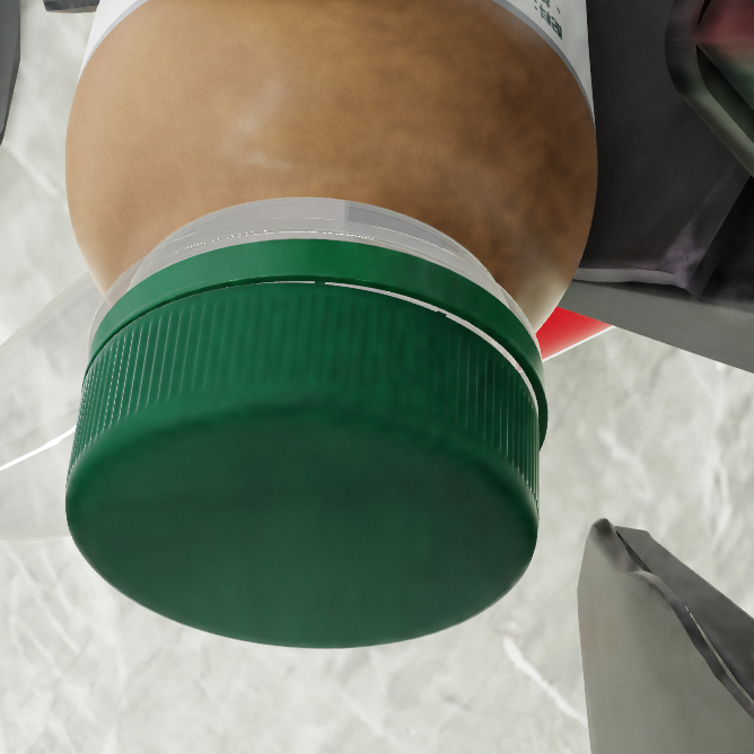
[request] What depth does the camera see the green cap at [294, 456] at? Give it in meters.
[reply] 0.122 metres
[request] Quick one: is the green cap at [294, 456] under 0.085 metres wide? Return a boolean.
[reply] True
